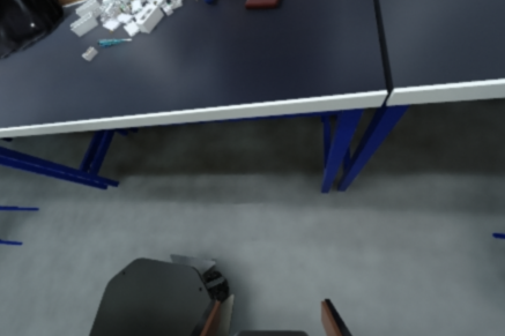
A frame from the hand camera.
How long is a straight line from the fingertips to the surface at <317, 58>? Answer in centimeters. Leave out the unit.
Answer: 41.5
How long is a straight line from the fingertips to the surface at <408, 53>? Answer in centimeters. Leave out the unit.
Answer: 44.1
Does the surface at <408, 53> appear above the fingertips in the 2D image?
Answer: yes
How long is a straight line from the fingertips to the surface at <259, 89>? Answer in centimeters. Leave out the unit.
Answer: 36.0
